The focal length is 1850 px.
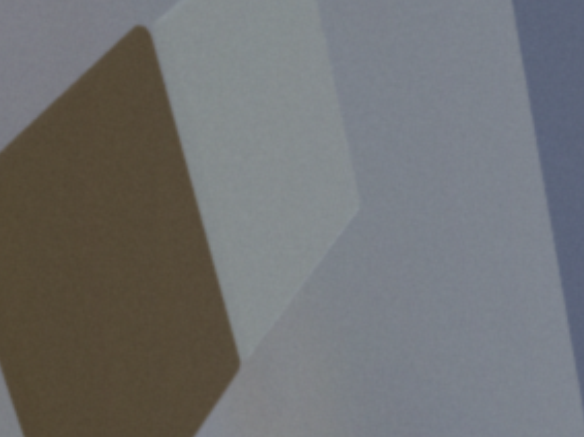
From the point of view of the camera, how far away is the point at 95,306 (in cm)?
37.4

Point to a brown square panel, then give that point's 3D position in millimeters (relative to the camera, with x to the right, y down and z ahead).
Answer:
(120, 293), at (-36, 16, 383)

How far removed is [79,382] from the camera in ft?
1.204

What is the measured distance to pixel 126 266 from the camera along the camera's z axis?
38.6 cm

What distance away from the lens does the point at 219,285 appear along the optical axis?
1.402ft

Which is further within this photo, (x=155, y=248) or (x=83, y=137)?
(x=155, y=248)

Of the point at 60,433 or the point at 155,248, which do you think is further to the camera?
the point at 155,248

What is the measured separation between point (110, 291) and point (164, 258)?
0.025 m

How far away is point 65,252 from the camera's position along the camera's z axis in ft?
1.193

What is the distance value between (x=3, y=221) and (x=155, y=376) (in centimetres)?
6.7

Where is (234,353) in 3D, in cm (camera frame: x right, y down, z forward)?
(-1.3, 3.2, 43.2)

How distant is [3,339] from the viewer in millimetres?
344

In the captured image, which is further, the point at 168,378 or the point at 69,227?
the point at 168,378

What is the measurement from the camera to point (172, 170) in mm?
406

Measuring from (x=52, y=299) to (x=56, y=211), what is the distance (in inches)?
0.69

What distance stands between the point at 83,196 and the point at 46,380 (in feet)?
0.128

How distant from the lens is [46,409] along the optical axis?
0.355 meters

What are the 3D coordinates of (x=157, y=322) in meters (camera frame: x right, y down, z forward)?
(-0.029, 0.022, 0.398)
